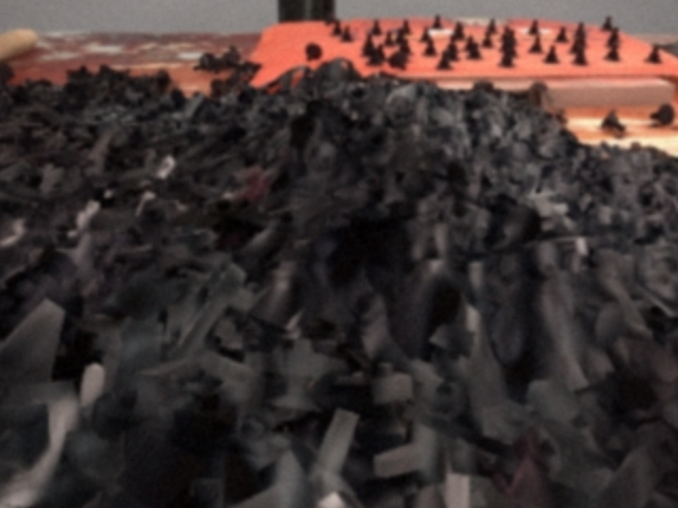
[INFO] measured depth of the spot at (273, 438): 121 millimeters
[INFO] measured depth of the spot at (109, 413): 118 millimeters
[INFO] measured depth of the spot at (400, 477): 135 millimeters
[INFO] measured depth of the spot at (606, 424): 172 millimeters
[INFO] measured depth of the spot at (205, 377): 145 millimeters
